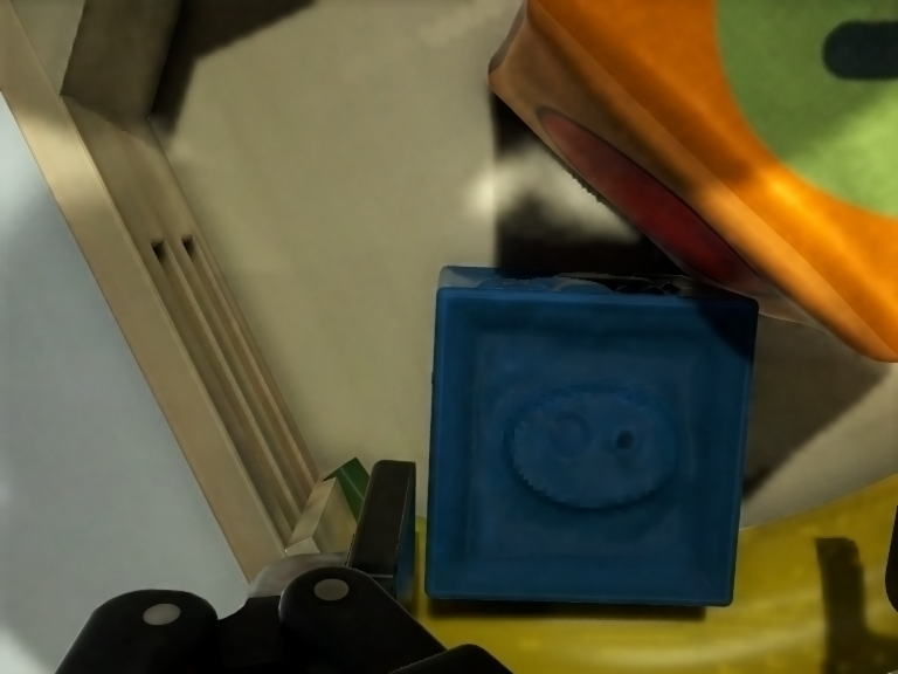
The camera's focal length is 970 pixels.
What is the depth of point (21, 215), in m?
0.216
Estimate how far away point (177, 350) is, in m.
0.167
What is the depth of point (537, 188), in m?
0.211
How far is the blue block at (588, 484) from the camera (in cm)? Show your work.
Physical size ~ 6.2 cm
Opposite edges: (584, 602), (598, 271)
Size in the image = sqrt((598 - 584)**2 + (602 - 271)**2) = 331 px
Depth = focal length * physical size / size in the image = 970 * 6.2 / 331 = 18.2 cm
